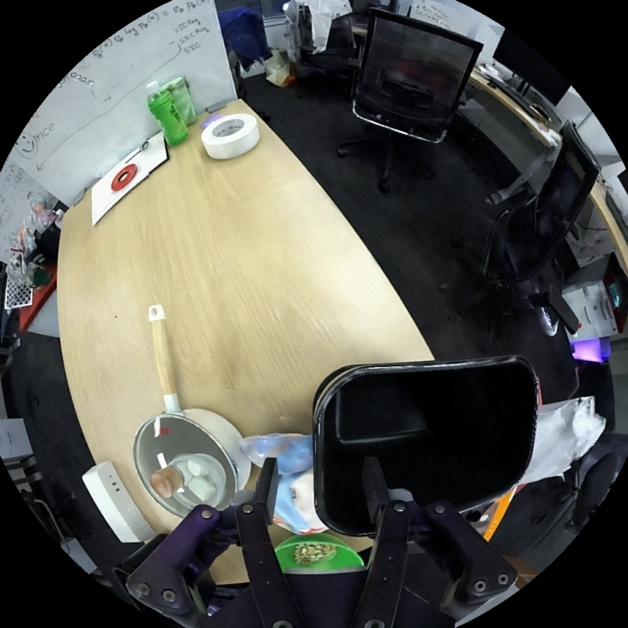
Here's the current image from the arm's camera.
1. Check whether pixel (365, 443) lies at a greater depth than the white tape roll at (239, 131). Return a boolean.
false
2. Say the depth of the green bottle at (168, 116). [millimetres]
365 millimetres
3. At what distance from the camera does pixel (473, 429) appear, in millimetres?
207 millimetres
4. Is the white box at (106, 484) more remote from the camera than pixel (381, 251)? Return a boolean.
false
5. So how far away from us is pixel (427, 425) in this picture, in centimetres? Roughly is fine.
28 centimetres
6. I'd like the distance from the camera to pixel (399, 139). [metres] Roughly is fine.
1.25 metres
